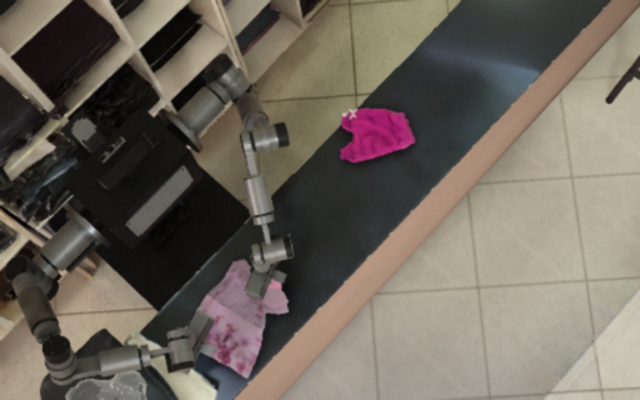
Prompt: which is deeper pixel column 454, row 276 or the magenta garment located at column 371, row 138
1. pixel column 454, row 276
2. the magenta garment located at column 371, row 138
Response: 1

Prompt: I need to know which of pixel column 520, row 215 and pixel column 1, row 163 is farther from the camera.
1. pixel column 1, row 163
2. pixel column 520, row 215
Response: 2

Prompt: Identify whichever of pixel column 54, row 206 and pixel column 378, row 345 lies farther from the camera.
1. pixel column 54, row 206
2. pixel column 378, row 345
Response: 2

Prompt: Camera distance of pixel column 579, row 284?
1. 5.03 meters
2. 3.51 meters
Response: 2

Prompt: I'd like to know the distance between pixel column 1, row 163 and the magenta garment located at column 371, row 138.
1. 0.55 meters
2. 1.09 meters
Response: 2

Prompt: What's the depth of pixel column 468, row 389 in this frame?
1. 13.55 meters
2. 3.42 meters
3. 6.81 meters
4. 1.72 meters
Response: 2

